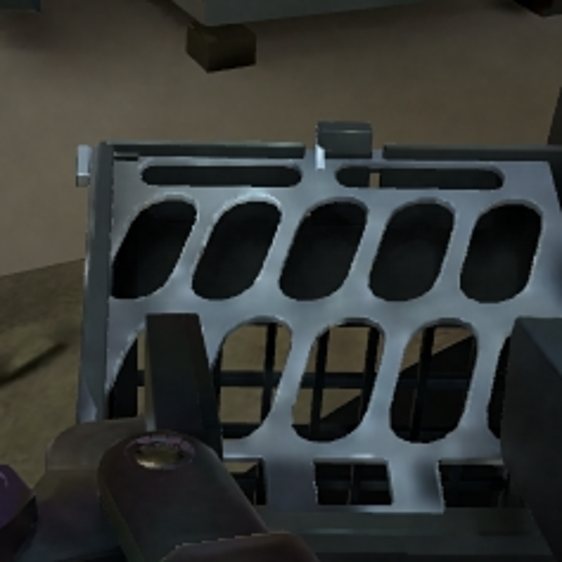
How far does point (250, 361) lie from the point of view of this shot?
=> 1.62 m
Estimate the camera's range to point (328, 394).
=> 1.58 m
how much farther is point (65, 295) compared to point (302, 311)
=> 1.49 m
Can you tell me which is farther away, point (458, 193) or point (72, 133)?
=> point (72, 133)
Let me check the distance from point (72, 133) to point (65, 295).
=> 0.47 m
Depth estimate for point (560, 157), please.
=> 0.24 m
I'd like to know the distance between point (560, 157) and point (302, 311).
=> 0.06 m
